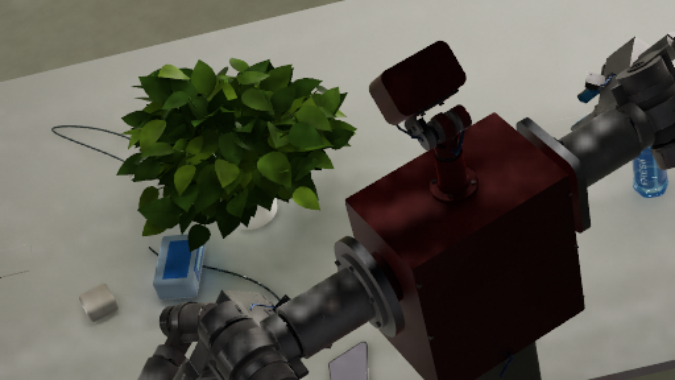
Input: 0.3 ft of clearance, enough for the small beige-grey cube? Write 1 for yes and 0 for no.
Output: 1
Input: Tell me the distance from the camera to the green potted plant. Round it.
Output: Approximately 10 ft.
